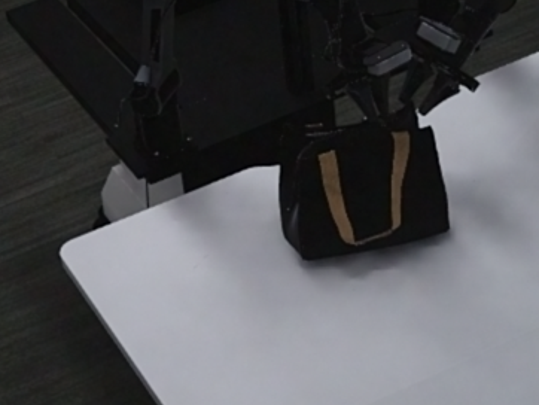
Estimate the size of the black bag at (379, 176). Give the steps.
Physical size ≈ 27.4 cm
Edge pixels: (278, 197), (440, 165)
Size in the image = √((440 - 278)² + (197 - 165)²) = 165 px
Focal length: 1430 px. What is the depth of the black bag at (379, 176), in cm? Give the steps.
Distance = focal length · physical size / size in the image = 1430 · 27.4 / 165 = 237.5 cm
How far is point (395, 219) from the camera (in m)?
2.28
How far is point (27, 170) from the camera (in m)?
3.98
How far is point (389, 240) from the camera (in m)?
2.33
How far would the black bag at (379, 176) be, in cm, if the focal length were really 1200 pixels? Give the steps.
Distance = focal length · physical size / size in the image = 1200 · 27.4 / 165 = 199.3 cm
